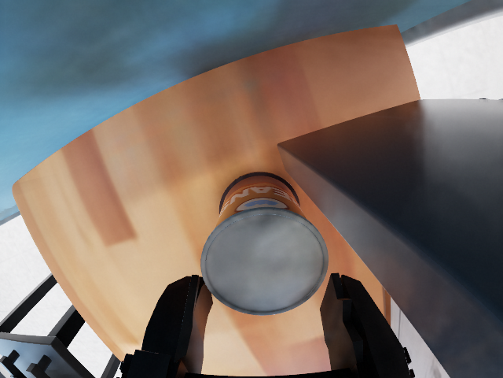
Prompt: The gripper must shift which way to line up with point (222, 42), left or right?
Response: Left

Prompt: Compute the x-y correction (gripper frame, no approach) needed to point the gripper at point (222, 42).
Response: 17mm left; 94mm up

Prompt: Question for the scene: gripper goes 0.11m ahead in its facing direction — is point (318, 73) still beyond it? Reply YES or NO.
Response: NO

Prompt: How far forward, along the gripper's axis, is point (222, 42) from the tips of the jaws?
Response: 36mm

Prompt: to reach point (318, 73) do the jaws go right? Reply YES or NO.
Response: YES

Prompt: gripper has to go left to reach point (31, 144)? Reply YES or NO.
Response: YES

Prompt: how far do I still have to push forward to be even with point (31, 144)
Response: 22mm

